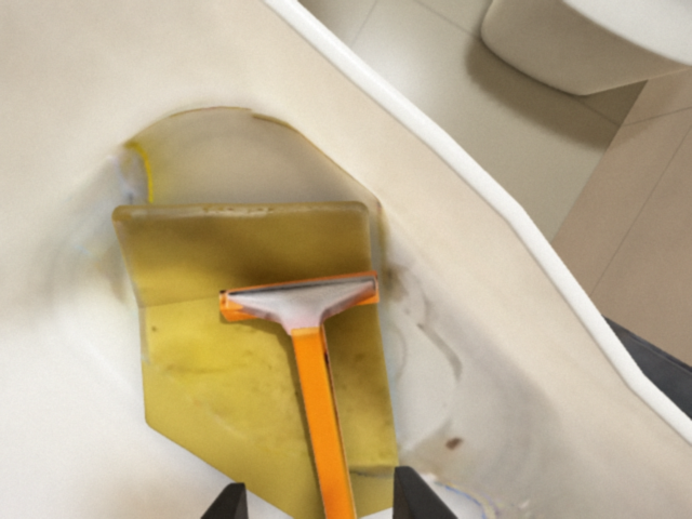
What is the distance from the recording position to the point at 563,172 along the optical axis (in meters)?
1.10

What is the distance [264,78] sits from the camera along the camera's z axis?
0.13 metres

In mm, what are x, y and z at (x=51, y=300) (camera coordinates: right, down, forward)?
(-92, 13, 191)

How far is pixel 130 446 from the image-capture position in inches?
7.42

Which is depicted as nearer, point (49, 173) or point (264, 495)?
point (49, 173)

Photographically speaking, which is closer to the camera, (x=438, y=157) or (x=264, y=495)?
(x=438, y=157)

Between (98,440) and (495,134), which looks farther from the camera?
(495,134)

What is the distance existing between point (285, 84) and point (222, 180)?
0.247 ft

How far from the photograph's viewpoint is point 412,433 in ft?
0.66

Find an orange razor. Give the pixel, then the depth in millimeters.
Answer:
(335, 454), 185 millimeters

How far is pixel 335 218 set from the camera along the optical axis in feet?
0.55

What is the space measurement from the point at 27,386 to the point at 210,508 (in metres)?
0.10

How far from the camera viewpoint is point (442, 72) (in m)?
1.08

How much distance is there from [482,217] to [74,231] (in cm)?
14.3

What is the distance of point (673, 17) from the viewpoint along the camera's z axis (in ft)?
2.46

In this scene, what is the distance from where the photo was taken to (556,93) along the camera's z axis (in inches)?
43.01

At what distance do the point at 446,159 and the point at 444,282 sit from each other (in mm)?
94

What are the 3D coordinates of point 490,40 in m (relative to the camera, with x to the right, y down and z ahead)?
(0.247, -0.375, 1.046)
